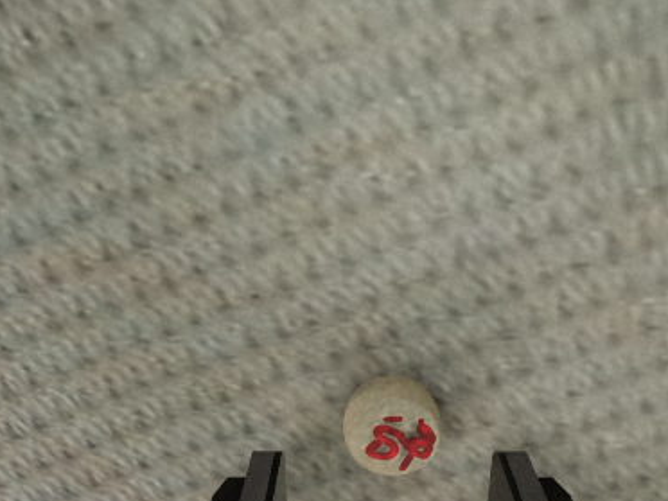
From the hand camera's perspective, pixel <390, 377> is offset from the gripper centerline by 1.5 cm up.
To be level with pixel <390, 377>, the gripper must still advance 2.2 cm.
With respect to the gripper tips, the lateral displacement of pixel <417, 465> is 0.8 cm right.
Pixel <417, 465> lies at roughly 14.0 cm from the camera.
